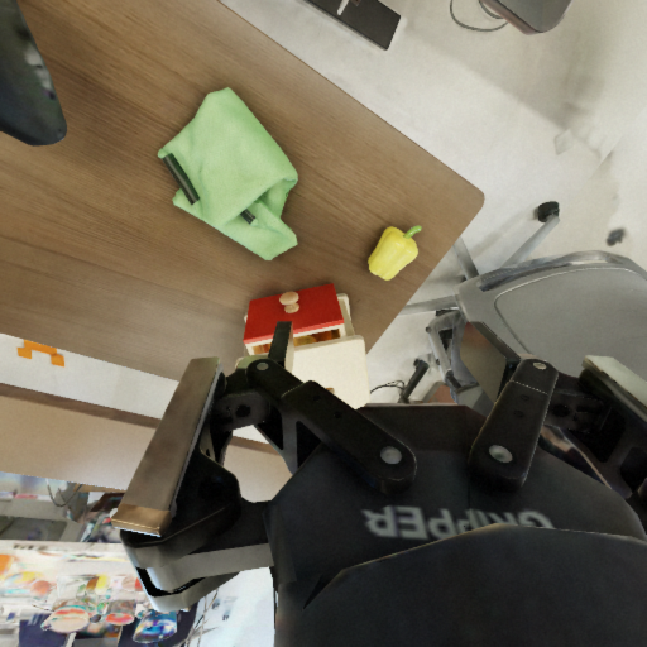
1. Depth of the green cloth at <205, 163> from the viewer?
Approx. 31.5 cm.
2. So how far is the yellow bell pepper at <399, 244> from the green cloth at <205, 163>?
Approx. 22.3 cm.
3. I'd like the distance from the camera to the yellow bell pepper at <399, 244>.
Approx. 36.6 cm.
4. How far is the spot at <109, 86> located from the spot at <469, 118>?
Approx. 101.6 cm.
5. the camera and the spot at <109, 86> less than 63 cm apart?
Yes.
